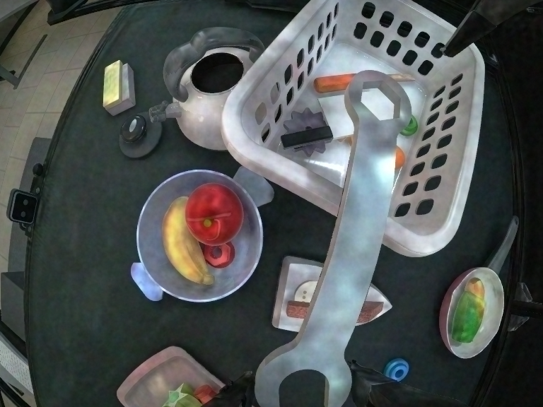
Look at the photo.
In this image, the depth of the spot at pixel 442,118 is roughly 221 mm.
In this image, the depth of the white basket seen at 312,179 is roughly 160 mm.
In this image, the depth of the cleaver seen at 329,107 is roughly 255 mm.
